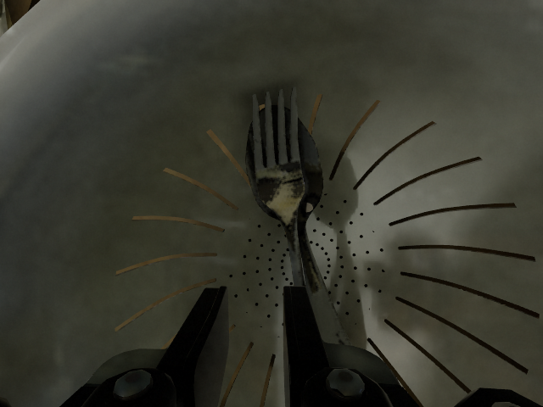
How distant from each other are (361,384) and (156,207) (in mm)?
136

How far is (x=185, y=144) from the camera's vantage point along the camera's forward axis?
12.9 centimetres

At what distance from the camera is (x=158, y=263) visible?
6.60 inches

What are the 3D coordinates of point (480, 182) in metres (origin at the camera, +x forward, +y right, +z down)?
(0.143, 0.109, -0.011)

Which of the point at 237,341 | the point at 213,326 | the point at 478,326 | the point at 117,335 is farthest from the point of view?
the point at 237,341

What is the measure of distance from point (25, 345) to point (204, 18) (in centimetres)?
11.8

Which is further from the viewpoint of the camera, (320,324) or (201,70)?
(320,324)

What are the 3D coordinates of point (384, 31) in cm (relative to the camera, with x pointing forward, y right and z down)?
(8.8, 3.6, -5.5)

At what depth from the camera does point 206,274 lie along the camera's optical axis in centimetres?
20.0

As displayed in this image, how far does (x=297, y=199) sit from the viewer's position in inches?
5.98

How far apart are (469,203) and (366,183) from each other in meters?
0.062

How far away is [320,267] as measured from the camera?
0.722 ft

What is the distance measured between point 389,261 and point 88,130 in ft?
0.666

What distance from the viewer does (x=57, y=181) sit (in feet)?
0.275

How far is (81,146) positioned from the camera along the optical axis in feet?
0.272

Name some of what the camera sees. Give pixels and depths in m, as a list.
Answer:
- fork [286,198]: 0.152 m

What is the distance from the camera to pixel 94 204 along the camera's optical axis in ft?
0.339

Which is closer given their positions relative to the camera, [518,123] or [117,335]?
[518,123]
